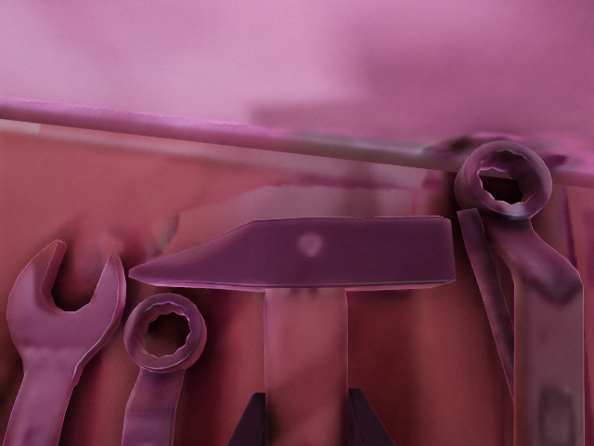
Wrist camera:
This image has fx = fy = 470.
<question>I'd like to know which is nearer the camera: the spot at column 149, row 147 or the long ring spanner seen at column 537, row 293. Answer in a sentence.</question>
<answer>Of the spot at column 149, row 147 and the long ring spanner seen at column 537, row 293, the lower depth value goes to the long ring spanner seen at column 537, row 293.</answer>
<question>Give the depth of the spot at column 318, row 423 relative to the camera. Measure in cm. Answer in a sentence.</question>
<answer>The spot at column 318, row 423 appears at a camera distance of 11.7 cm.</answer>
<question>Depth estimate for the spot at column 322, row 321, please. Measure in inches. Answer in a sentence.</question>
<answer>From where the picture was taken, the spot at column 322, row 321 is about 4.8 in away.</answer>
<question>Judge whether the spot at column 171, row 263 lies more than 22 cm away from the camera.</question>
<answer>no</answer>
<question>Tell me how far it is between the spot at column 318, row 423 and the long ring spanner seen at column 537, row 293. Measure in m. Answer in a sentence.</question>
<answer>Measured in 3D, the distance from the spot at column 318, row 423 to the long ring spanner seen at column 537, row 293 is 0.068 m.</answer>
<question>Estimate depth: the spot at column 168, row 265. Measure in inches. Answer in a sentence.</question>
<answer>Looking through the camera, the spot at column 168, row 265 is about 4.9 in away.</answer>
